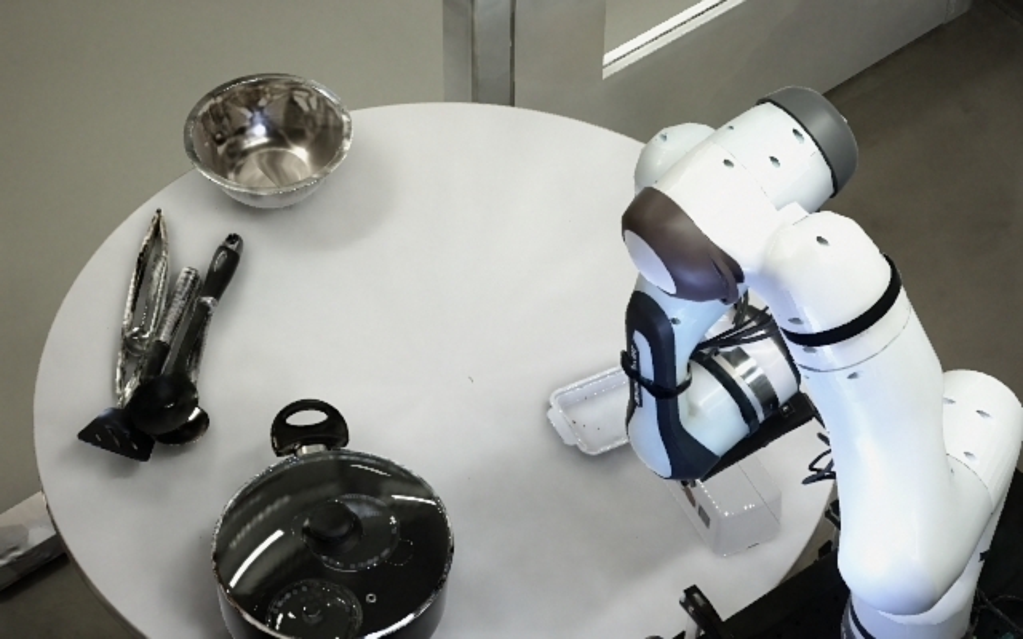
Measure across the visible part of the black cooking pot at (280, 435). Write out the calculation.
True size ≈ 8.0 cm
Edge pixels: (270, 431), (345, 420)
Size in pixels = √((345 - 270)² + (431 - 420)²) = 76 px
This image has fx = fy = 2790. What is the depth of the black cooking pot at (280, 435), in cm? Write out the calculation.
Distance = focal length × true size / size in pixels = 2790 × 8.0 / 76 = 293.7 cm
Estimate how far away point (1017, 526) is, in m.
2.902
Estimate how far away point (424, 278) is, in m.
3.257
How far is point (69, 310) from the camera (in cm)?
322.0
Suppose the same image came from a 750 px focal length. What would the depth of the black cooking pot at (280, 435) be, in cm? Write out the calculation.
Distance = focal length × true size / size in pixels = 750 × 8.0 / 76 = 78.9 cm
